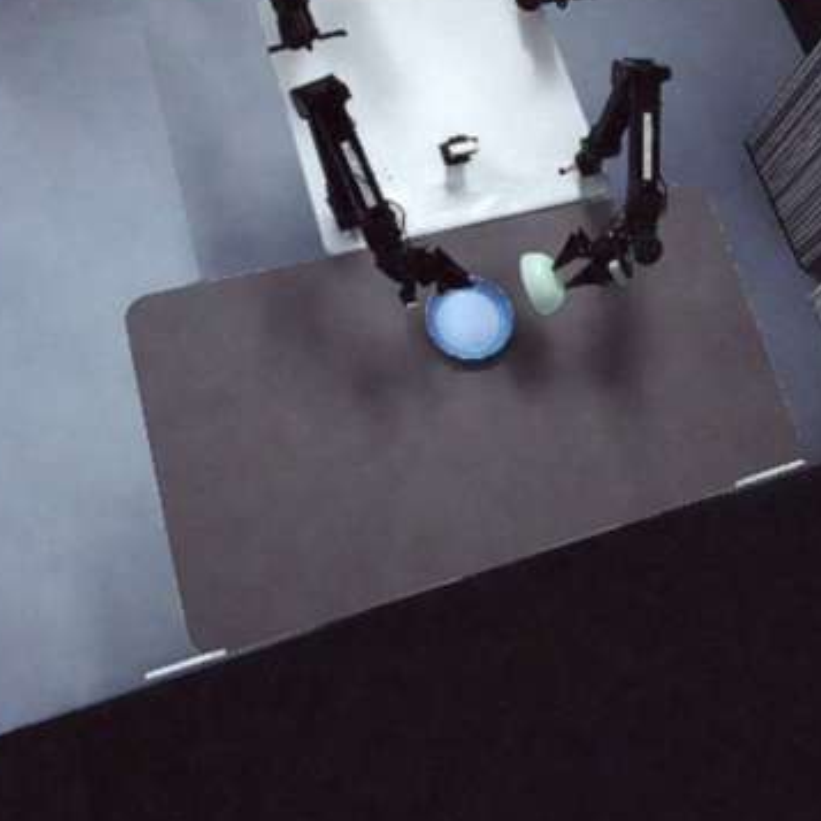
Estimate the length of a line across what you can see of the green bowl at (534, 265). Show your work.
Actual span ≈ 12.4 cm
Edge pixels: (529, 253), (556, 306)
Apparent span = √((556 − 529)² + (306 − 253)²) = 59 px
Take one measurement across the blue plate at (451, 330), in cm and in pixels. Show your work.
Actual span ≈ 19.6 cm
Edge pixels: (425, 317), (512, 317)
Apparent span = 512 − 425 = 87 px
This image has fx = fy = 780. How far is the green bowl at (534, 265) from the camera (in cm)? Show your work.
Distance = focal length × actual span / apparent span = 780 × 12.4 / 59 = 163.9 cm
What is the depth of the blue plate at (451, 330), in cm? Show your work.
Distance = focal length × actual span / apparent span = 780 × 19.6 / 87 = 175.7 cm
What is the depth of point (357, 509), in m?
1.606
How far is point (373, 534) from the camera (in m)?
1.596
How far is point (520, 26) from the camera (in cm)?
201.0
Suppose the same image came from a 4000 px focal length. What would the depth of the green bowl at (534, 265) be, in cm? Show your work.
Distance = focal length × actual span / apparent span = 4000 × 12.4 / 59 = 840.7 cm
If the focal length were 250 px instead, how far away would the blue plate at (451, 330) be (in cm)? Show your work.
Distance = focal length × actual span / apparent span = 250 × 19.6 / 87 = 56.3 cm
